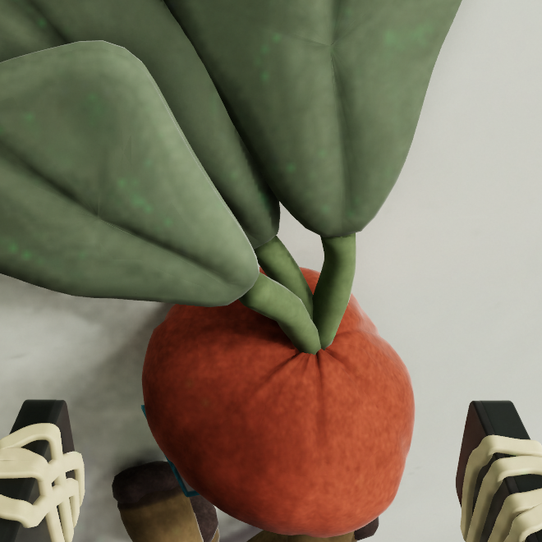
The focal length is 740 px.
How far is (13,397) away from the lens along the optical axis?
24.3cm

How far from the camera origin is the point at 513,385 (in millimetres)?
325

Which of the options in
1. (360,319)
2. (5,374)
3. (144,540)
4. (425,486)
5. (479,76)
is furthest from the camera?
(425,486)

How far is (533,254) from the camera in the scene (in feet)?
0.807

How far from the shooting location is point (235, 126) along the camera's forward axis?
0.479ft

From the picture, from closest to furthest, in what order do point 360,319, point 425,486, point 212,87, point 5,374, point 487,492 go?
1. point 487,492
2. point 212,87
3. point 360,319
4. point 5,374
5. point 425,486

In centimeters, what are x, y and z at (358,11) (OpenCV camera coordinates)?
(1.6, -4.6, 13.1)

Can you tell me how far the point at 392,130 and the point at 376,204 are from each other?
1.7 cm

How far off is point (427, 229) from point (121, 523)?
21.7 cm

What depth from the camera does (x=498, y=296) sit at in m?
0.262

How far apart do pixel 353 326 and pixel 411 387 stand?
0.106 ft

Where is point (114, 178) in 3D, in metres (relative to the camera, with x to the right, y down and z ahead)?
(-0.028, -0.016, 0.129)

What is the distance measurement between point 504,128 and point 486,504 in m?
0.112

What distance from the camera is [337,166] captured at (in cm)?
15.1

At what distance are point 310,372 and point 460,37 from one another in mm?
87

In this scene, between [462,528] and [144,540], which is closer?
[462,528]

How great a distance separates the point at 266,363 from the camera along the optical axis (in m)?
0.183

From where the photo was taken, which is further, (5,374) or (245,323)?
(5,374)

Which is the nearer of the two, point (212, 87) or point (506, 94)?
point (212, 87)

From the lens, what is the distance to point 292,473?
18.0cm

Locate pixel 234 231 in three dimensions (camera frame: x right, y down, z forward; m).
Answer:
(-0.007, -0.008, 0.145)

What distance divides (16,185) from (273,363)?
0.082m

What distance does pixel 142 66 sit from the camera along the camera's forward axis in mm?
121
